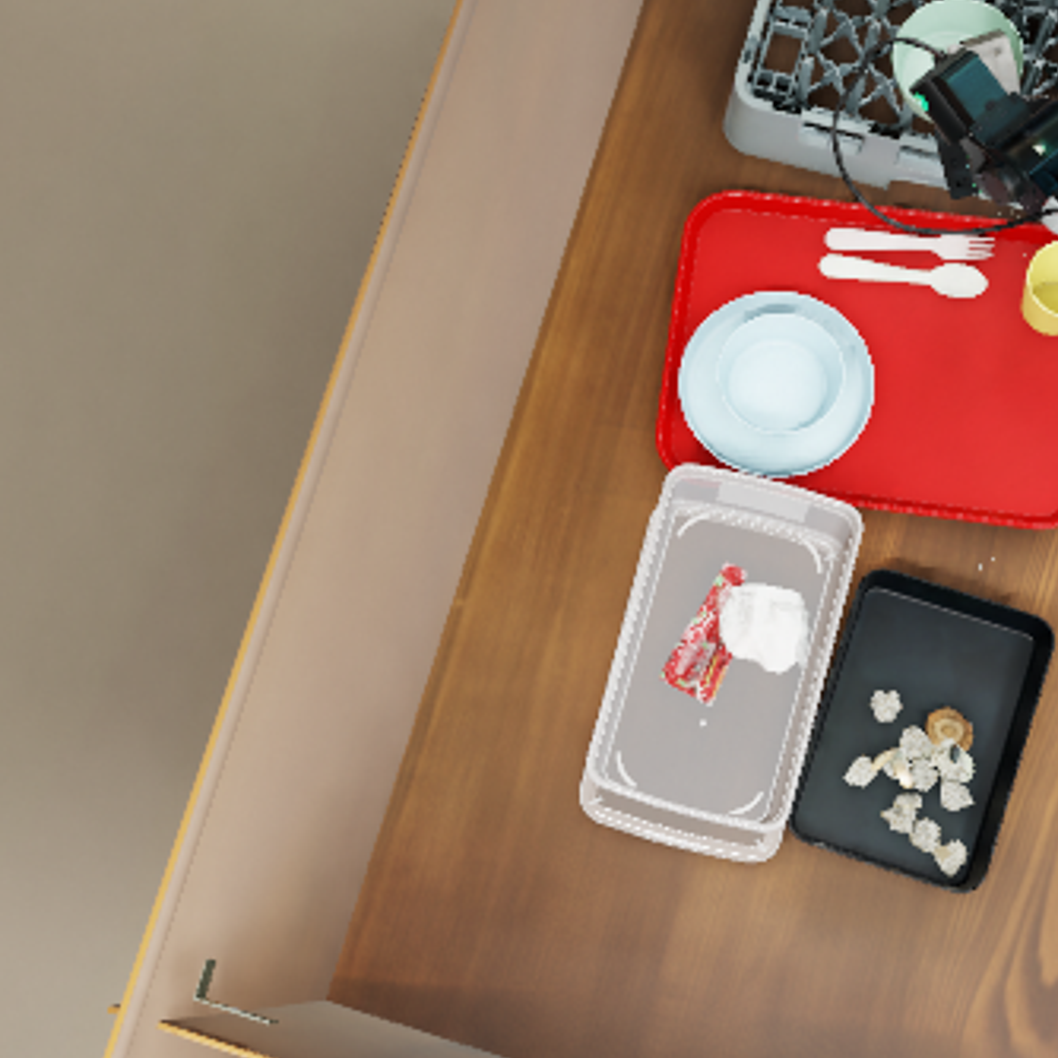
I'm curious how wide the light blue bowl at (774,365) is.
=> 0.12 m
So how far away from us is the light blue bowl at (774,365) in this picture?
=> 2.12 m
